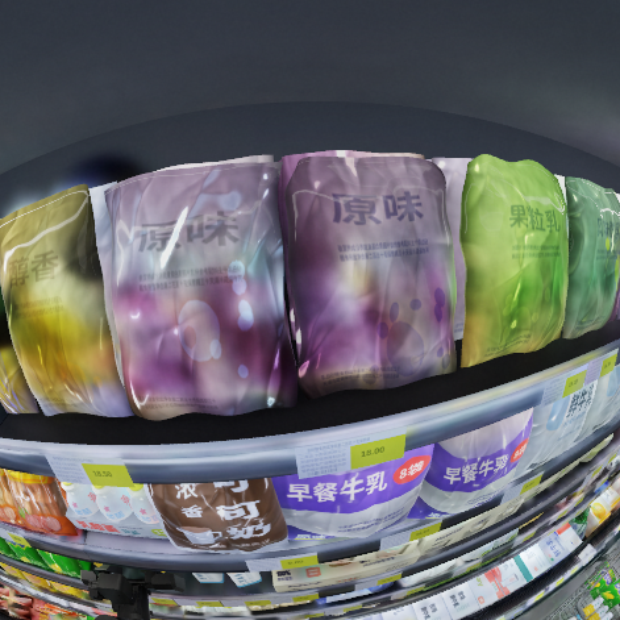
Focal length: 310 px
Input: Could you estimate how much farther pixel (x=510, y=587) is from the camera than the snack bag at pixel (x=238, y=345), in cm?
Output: 41.1
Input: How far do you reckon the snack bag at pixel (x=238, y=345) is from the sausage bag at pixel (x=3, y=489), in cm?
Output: 50.6
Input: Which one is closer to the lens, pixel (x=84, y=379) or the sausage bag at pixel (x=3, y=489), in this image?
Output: pixel (x=84, y=379)
